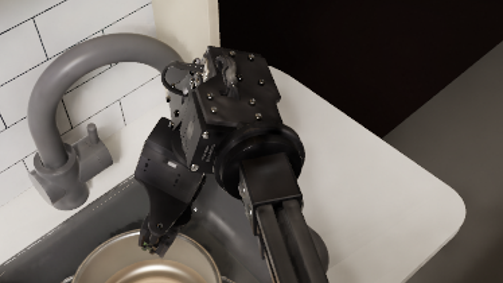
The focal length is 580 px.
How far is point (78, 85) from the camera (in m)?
0.46
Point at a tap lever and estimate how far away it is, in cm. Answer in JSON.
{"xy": [92, 128], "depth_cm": 45.1}
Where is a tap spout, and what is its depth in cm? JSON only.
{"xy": [156, 53], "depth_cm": 40.1}
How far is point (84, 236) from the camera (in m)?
0.48
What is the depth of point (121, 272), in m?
0.51
